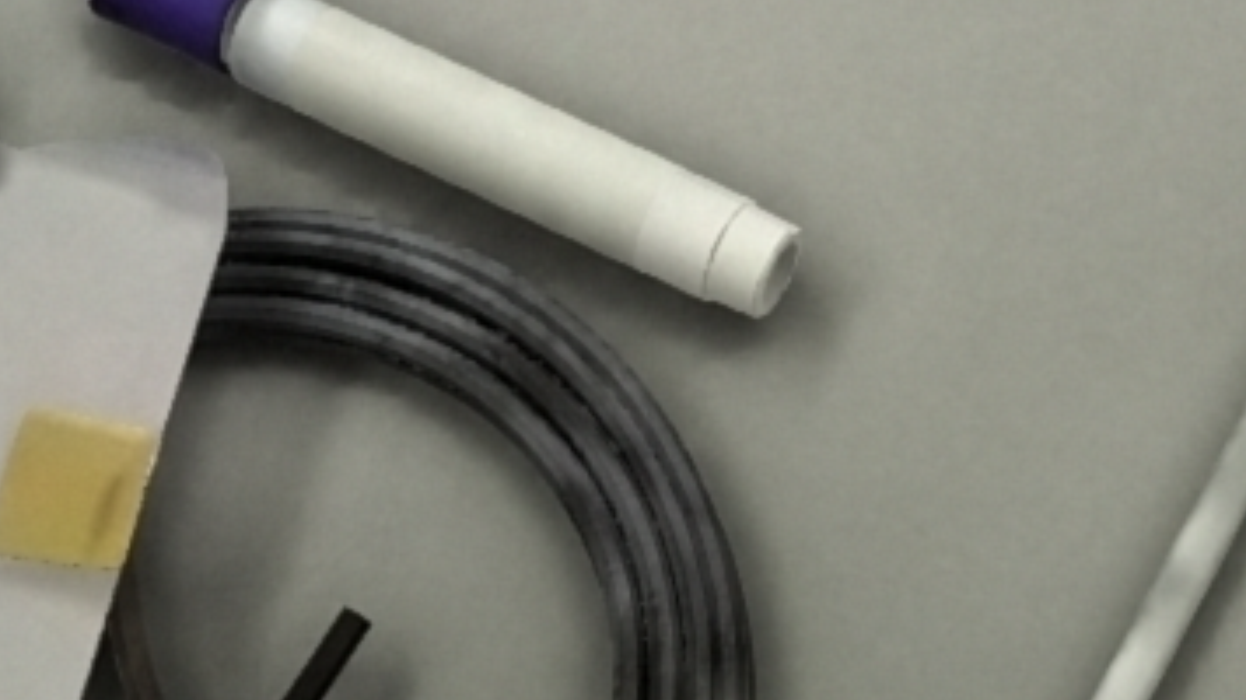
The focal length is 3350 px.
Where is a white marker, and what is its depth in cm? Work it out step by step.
Position in the image: (281, 61)
Opposite edges: (484, 199), (531, 98)
Size in pixels = √((531 − 484)² + (199 − 98)²) = 111 px
Physical size ≈ 1.8 cm
Distance from the camera = focal length × physical size ÷ size in pixels = 3350 × 1.8 ÷ 111 = 54.3 cm
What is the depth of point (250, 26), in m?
0.535
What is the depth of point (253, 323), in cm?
53.4
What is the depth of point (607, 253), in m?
0.534
